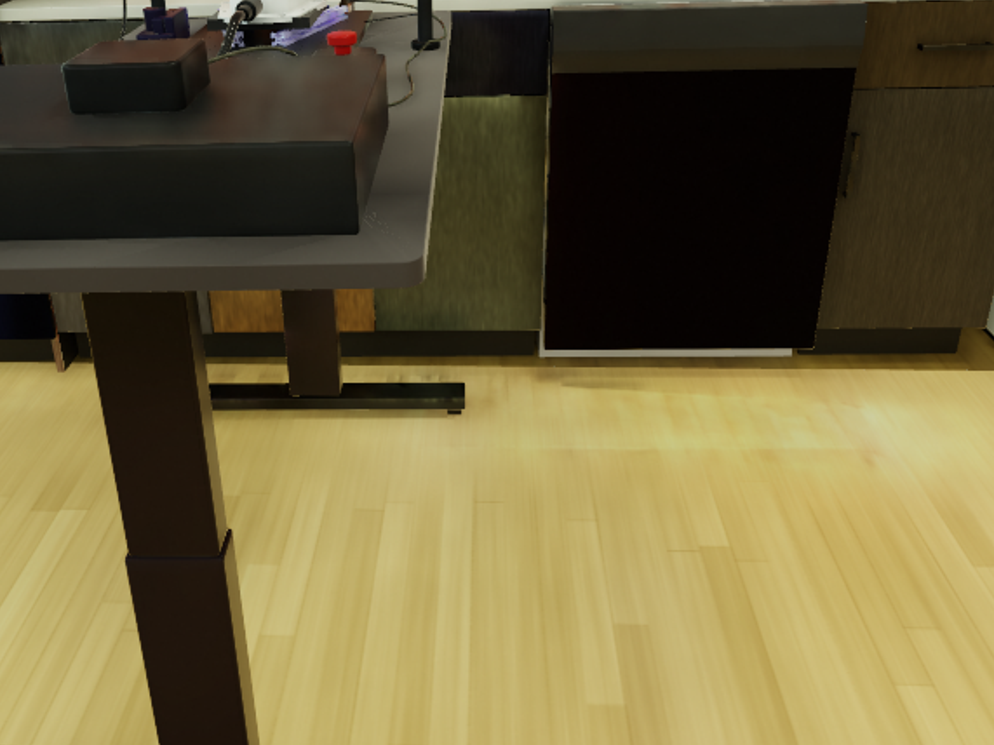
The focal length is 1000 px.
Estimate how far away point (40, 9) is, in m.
2.058
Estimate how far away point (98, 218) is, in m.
0.920
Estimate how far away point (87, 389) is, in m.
2.347
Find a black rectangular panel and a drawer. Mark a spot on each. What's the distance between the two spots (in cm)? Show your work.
Black rectangular panel: pixel (660, 119), depth: about 203.3 cm
Drawer: pixel (906, 26), depth: about 199.1 cm
Offset in the image plane: about 51.1 cm
Depth offset = 203.3 - 199.1 = 4.2 cm
Distance = sqrt(offset in the image plane^2 + depth offset^2) = sqrt(51.1^2 + 4.2^2) = 51.3 cm
